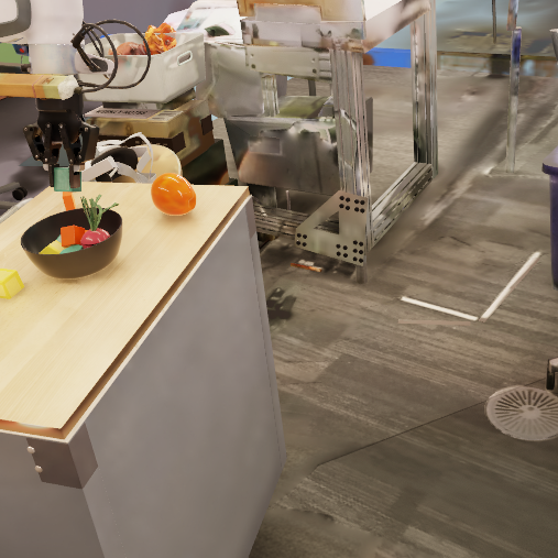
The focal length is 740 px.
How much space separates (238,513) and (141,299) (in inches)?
23.86

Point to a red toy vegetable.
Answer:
[88, 239]

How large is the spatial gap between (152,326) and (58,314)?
0.495ft

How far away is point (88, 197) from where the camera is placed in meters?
1.510

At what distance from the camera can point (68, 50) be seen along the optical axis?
44.40 inches

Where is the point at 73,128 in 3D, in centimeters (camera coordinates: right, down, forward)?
(-33.0, -24.2, 117.1)

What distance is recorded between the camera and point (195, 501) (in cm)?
131.2

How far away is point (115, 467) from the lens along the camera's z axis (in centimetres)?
103.0

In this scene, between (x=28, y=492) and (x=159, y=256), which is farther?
(x=159, y=256)

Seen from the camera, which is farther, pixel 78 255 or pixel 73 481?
pixel 78 255

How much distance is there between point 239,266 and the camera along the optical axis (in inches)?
56.80

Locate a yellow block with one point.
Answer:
[8, 287]

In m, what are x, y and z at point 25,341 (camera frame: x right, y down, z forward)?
(-0.370, 0.092, 1.076)

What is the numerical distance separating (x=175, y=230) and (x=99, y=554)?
1.852 ft

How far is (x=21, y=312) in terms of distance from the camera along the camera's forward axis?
45.23 inches

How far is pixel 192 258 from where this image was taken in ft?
4.073

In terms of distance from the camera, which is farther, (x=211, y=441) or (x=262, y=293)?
(x=262, y=293)

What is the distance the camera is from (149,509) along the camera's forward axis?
1140mm

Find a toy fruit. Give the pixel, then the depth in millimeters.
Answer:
[181,201], 1344 millimeters

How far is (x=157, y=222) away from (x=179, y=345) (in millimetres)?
277
